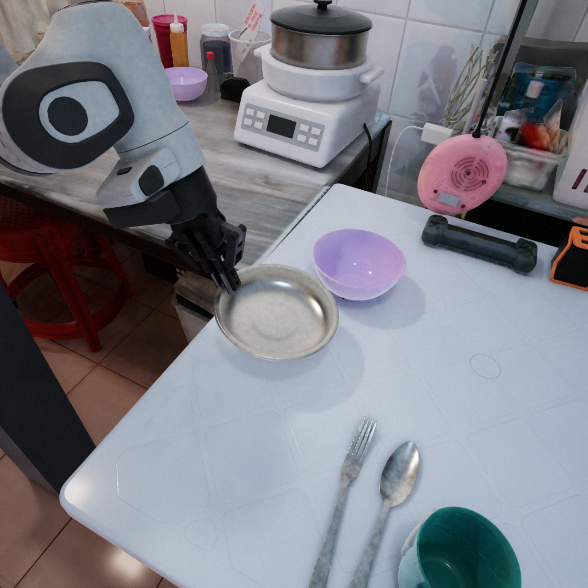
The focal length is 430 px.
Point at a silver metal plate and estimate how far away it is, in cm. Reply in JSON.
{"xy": [272, 317], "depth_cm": 60.3}
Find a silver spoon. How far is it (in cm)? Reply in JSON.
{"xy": [395, 481], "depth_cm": 49.9}
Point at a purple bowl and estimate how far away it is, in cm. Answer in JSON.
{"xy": [333, 253], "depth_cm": 75.2}
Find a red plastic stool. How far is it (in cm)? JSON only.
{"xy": [19, 219], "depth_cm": 125.6}
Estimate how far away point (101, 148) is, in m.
0.418
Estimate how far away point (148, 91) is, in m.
0.436
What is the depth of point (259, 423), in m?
0.544
